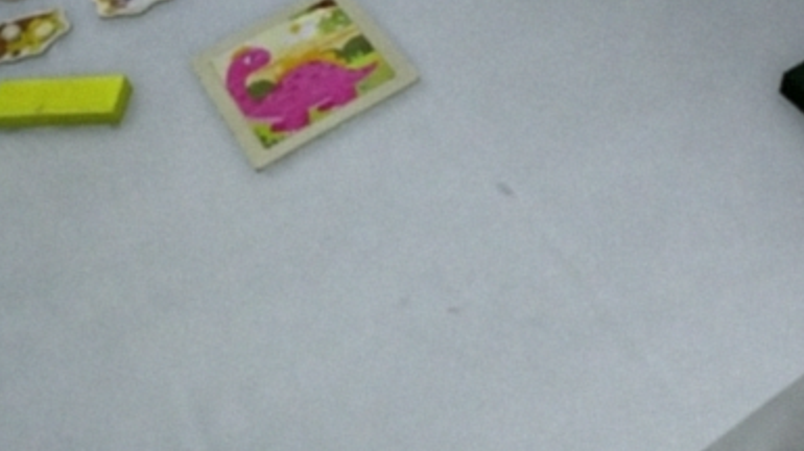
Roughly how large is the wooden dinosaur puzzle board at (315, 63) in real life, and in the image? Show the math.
True size ≈ 11.1 cm
Edge pixels: (223, 117), (379, 28)
Apparent size = √((379 - 223)² + (117 - 28)²) = 180 px
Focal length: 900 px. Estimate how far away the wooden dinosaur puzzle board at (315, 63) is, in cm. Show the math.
Distance = focal length · true size / apparent size = 900 · 11.1 / 180 = 55.5 cm
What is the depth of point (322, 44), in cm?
56.2
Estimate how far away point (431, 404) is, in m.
0.412
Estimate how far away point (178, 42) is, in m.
0.593
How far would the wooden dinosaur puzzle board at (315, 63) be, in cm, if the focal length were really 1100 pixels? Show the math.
Distance = focal length · true size / apparent size = 1100 · 11.1 / 180 = 67.8 cm
